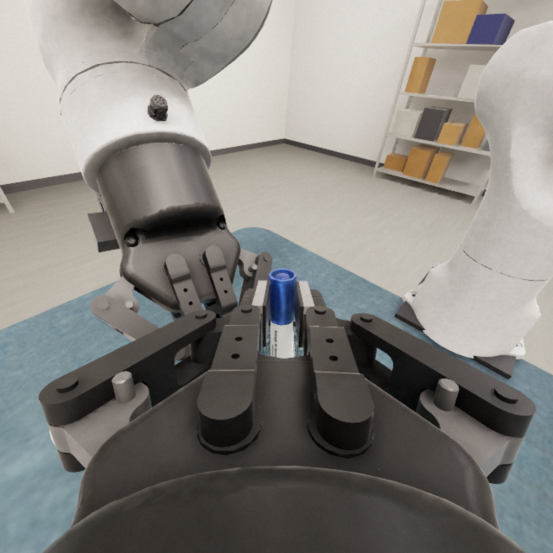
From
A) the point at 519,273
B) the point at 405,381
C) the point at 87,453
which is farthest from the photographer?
the point at 519,273

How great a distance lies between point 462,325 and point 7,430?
0.58m

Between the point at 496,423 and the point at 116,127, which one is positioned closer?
the point at 496,423

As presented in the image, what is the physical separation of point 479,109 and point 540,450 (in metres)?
0.41

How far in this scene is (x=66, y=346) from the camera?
0.38 m

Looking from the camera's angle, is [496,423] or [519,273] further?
[519,273]

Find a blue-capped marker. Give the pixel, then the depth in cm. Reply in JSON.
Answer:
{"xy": [284, 334], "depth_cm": 16.6}

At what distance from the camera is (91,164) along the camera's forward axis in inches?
6.47

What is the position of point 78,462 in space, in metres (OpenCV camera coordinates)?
(-0.054, 0.051, 0.073)

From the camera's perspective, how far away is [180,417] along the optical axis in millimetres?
64

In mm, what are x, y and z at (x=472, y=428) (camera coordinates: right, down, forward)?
(51, 40, 70)

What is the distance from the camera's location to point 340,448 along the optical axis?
0.182 feet

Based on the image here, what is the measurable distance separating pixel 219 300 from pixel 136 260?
57 millimetres

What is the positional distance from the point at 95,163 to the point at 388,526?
208 mm

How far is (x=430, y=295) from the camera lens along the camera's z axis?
17.07 inches

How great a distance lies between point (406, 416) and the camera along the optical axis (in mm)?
65

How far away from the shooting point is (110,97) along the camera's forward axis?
0.15 meters

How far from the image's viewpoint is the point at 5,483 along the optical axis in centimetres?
25.5
